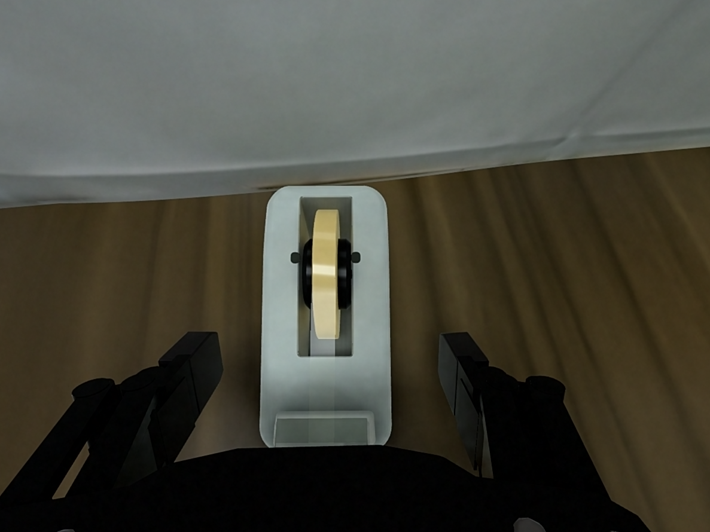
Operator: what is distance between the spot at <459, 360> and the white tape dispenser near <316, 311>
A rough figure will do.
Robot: About 5 centimetres
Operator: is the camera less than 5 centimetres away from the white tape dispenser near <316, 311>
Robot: No
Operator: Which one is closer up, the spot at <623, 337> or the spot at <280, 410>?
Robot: The spot at <280, 410>
